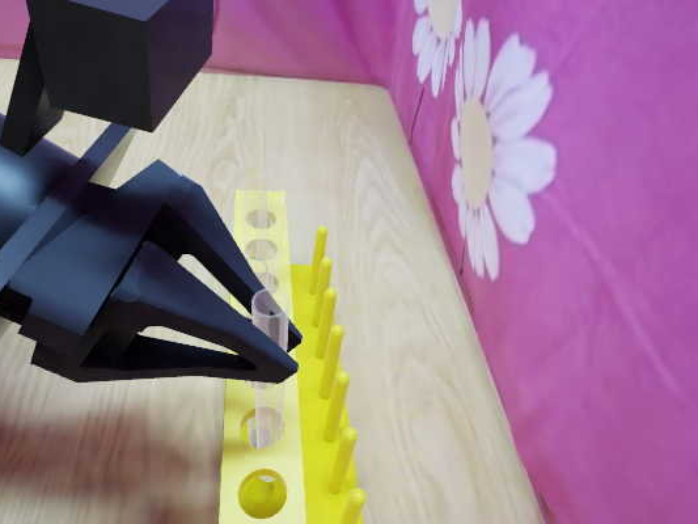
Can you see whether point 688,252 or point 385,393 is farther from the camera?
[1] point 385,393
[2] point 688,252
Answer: 1
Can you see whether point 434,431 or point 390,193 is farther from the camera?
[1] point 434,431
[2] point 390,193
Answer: 2
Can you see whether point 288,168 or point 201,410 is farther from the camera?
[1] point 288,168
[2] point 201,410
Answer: 1
